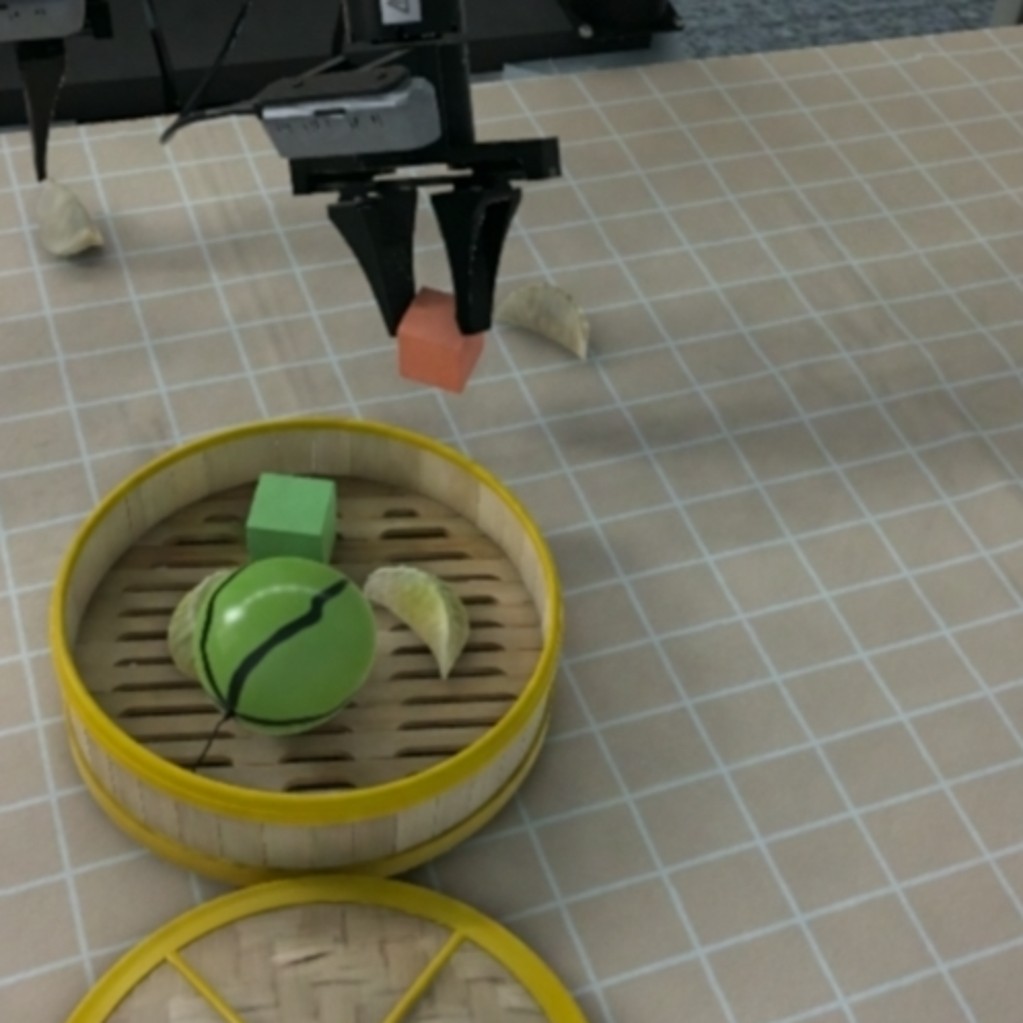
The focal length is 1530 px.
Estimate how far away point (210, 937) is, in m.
0.605
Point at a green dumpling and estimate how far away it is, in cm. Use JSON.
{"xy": [408, 595], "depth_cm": 69.2}
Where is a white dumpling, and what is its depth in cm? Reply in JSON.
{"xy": [66, 217], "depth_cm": 88.4}
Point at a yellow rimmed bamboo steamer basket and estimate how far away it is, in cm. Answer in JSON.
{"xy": [87, 647], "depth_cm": 68.0}
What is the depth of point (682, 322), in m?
0.902
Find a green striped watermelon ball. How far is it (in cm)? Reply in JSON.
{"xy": [262, 674], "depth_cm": 60.9}
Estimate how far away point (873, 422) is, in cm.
85.9
